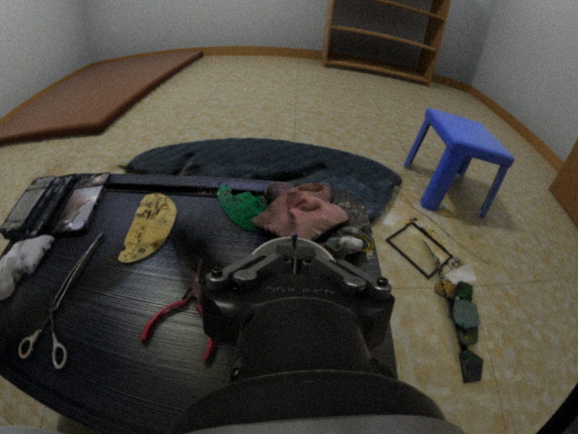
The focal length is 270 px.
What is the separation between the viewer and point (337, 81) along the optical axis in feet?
5.974

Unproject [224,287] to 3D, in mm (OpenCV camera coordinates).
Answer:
(-29, 32, 117)

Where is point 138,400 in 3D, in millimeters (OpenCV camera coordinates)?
(-146, 176, 191)

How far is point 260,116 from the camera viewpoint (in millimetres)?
1239

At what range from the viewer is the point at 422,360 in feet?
1.549

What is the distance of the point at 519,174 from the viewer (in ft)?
3.697

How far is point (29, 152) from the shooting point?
990 mm

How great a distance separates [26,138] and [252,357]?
6.400 ft

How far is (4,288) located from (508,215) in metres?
1.451

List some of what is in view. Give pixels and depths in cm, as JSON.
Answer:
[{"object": "pink rag", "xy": [294, 213], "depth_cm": 32.7}, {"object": "blue plastic stool", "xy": [464, 133], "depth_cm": 70.7}, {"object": "opened phone", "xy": [66, 225], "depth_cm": 32.7}, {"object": "white handled scissors", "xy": [58, 344], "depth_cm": 20.4}]

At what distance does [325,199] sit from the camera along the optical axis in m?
0.389

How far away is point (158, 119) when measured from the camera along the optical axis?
119.0 cm

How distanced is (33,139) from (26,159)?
0.242 meters

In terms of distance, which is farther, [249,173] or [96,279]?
[249,173]

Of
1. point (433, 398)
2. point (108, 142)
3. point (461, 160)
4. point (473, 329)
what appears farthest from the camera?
point (108, 142)

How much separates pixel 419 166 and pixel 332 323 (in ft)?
3.635

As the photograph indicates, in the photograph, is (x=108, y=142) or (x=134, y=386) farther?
(x=108, y=142)

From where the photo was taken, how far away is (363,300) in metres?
0.117
